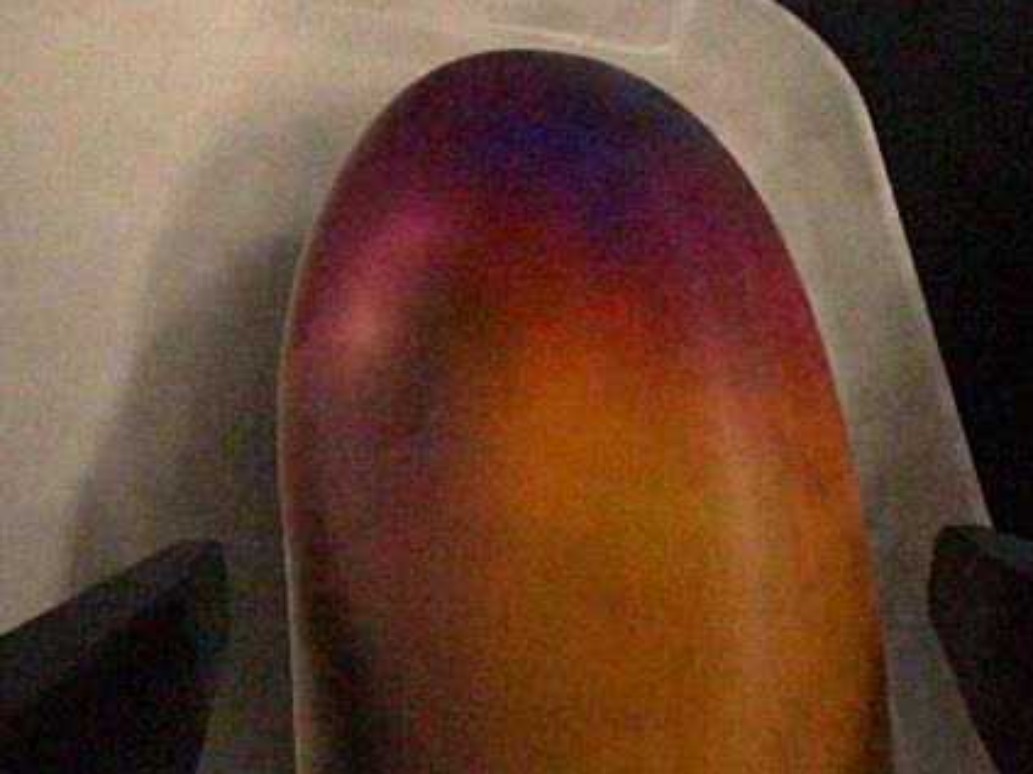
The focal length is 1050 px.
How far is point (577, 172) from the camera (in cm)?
10.7
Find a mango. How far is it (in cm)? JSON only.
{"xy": [670, 645], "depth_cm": 8.8}
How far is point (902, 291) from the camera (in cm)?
17.4
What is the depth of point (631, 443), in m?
0.095
